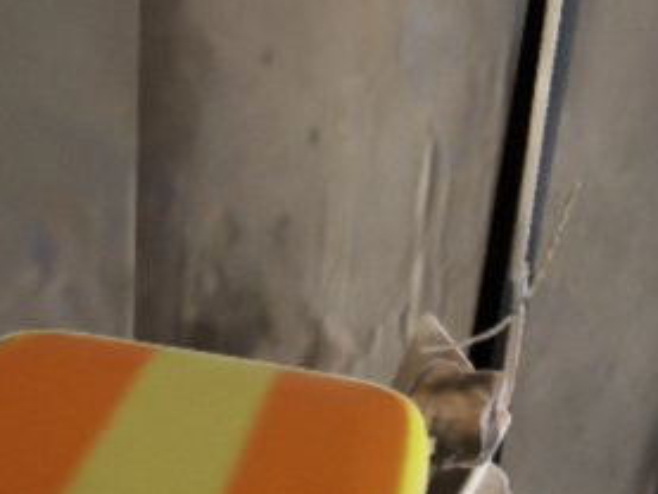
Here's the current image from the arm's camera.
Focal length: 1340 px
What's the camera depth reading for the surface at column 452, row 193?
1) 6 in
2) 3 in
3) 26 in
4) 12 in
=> 3
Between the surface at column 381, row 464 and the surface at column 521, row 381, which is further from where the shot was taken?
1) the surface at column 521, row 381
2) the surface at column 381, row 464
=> 1
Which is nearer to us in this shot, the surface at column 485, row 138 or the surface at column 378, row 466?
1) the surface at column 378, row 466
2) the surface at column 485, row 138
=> 1
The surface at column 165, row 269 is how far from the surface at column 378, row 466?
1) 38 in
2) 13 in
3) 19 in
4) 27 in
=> 2
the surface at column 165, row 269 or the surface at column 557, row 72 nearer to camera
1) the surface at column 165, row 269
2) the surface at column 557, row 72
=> 1
